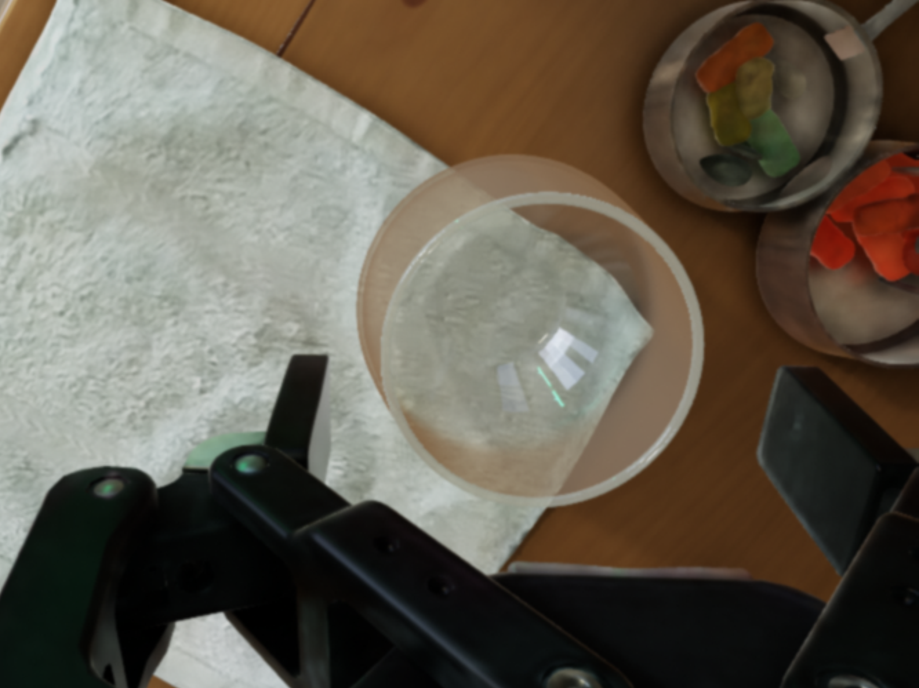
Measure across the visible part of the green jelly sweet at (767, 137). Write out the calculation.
Actual span ≈ 2.0 cm
Edges: (756, 118), (787, 172)
Span in the image = √((787 - 756)² + (172 - 118)²) = 62 px
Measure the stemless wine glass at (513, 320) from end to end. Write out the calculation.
Actual span ≈ 9.1 cm
Edges: (397, 204), (653, 460)
Span in the image = √((653 - 397)² + (460 - 204)²) = 362 px
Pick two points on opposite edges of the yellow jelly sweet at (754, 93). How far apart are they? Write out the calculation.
Actual span ≈ 1.8 cm
Edges: (754, 58), (754, 118)
Span in the image = 118 - 58 = 60 px
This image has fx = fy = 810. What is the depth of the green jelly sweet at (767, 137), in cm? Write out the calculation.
Distance = focal length × actual span / span in the image = 810 × 2.0 / 62 = 26.1 cm
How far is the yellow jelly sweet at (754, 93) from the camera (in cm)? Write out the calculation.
Distance = focal length × actual span / span in the image = 810 × 1.8 / 60 = 24.3 cm
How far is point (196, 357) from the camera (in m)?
0.290
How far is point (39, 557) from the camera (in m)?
0.095
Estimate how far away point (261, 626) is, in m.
0.117
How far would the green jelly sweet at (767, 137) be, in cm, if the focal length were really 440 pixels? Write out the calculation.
Distance = focal length × actual span / span in the image = 440 × 2.0 / 62 = 14.2 cm
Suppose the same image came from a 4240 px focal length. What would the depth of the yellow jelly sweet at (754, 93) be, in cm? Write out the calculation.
Distance = focal length × actual span / span in the image = 4240 × 1.8 / 60 = 127.2 cm
